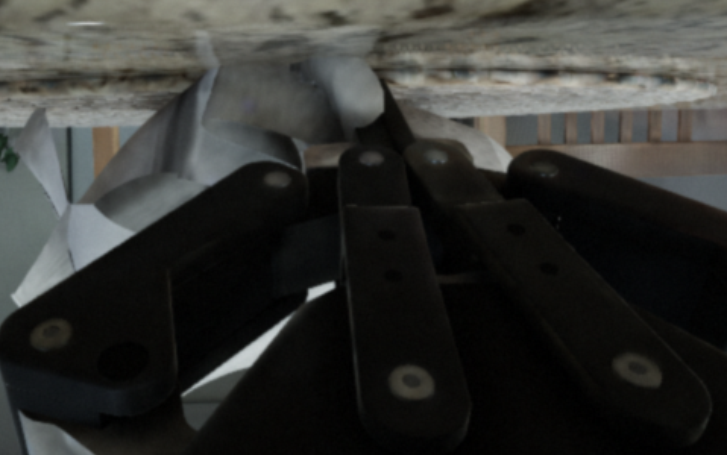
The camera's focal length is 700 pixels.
Operator: How far off is the round placemat at [96, 91] from whoever took this picture?
Robot: Roughly 16.2 cm
Operator: what is distance of the spot at pixel [32, 137] to the camera
Robot: Roughly 19.5 cm
Operator: Please report the distance between the lens and the spot at pixel [240, 304].
Robot: Roughly 11.9 cm
Operator: Length of the straight line joining the spot at pixel [648, 197] and the round placemat at [96, 91]?
Robot: Roughly 12.2 cm
Operator: So how far away from us is the spot at pixel [208, 328] in this picture?
Robot: Roughly 11.5 cm
